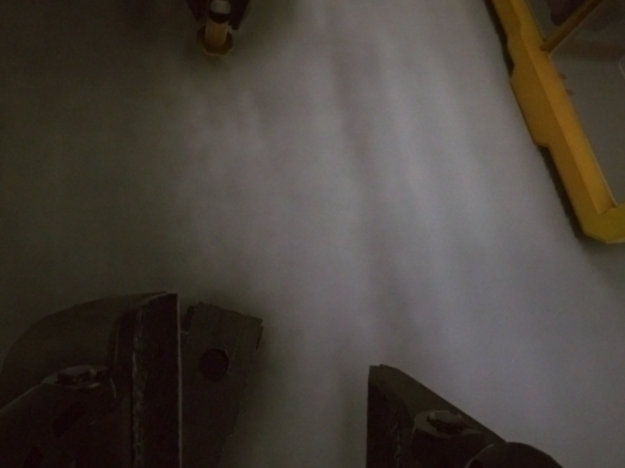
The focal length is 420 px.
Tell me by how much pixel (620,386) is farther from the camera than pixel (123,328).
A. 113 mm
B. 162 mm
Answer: B
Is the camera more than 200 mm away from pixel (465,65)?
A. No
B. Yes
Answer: B
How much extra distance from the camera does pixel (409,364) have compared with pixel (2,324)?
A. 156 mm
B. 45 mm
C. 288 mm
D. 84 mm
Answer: B
